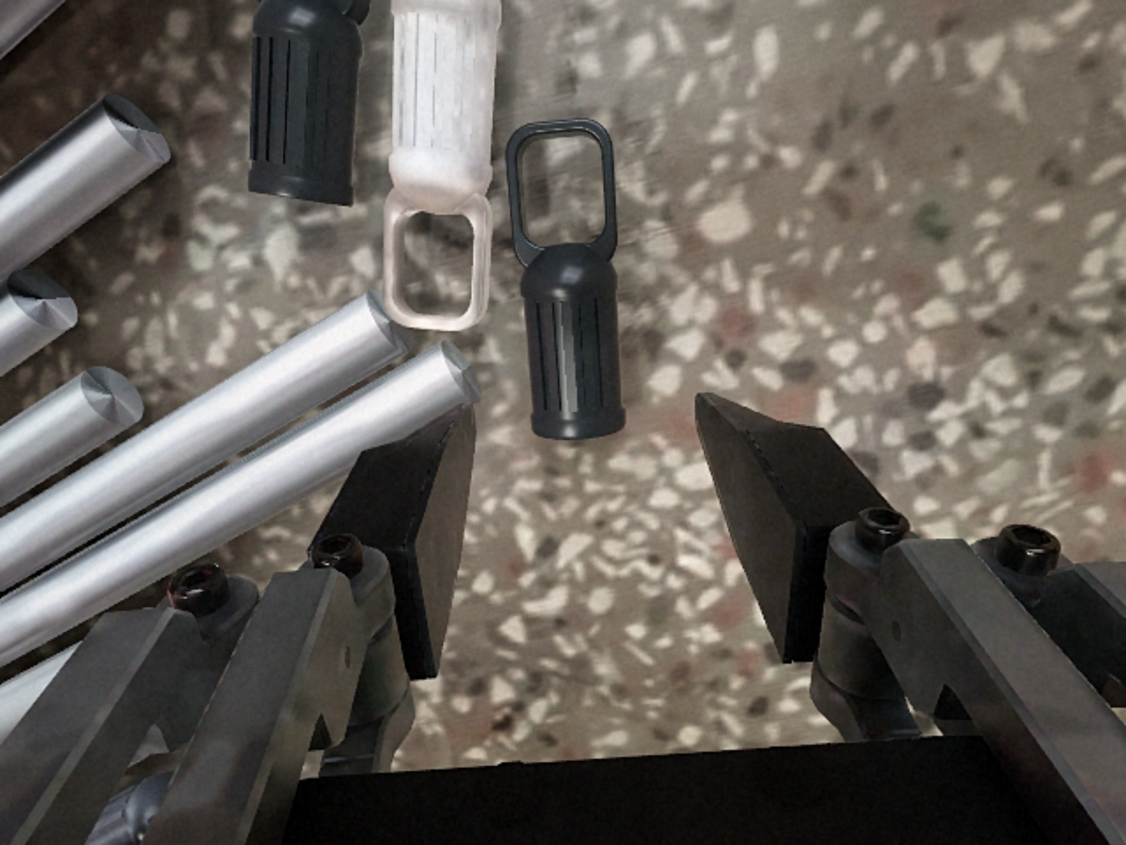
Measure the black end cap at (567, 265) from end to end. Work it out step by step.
Physical span ≈ 8.3 cm
Endpoints: (556, 120), (581, 439)
Span in pixels = √((581 − 556)² + (439 − 120)²) = 320 px
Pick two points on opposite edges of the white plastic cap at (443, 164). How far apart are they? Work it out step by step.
Physical span ≈ 2.6 cm
Endpoints: (389, 162), (490, 166)
Span in pixels = √((490 − 389)² + (166 − 162)²) = 101 px
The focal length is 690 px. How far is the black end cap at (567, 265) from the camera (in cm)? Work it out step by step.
Distance from the camera = focal length × physical span ÷ span in pixels = 690 × 8.3 ÷ 320 = 17.9 cm
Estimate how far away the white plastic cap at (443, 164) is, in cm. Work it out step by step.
Distance from the camera = focal length × physical span ÷ span in pixels = 690 × 2.6 ÷ 101 = 17.8 cm
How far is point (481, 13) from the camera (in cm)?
17.0
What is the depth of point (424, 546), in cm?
8.5
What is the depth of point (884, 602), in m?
0.066
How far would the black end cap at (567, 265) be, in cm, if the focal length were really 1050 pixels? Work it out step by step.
Distance from the camera = focal length × physical span ÷ span in pixels = 1050 × 8.3 ÷ 320 = 27.2 cm
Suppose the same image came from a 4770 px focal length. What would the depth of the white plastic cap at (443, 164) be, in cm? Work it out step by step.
Distance from the camera = focal length × physical span ÷ span in pixels = 4770 × 2.6 ÷ 101 = 122.8 cm
